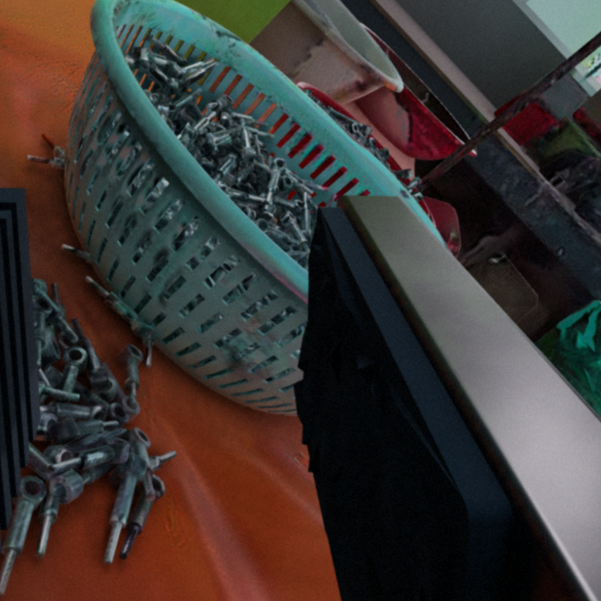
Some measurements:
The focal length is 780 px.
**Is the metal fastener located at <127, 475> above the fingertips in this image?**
No.

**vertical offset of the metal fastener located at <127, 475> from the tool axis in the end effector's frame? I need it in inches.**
6.2 inches down.

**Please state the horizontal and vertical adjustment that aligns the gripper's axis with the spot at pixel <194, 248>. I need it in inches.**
0.2 inches right, 3.7 inches down.

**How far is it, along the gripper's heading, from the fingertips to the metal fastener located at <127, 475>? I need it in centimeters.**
17.7 centimeters.

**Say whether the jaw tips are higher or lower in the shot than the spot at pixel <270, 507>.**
Higher.

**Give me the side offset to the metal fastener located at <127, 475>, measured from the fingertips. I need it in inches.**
0.9 inches left.

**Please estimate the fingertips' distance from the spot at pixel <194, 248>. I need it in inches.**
10.6 inches.

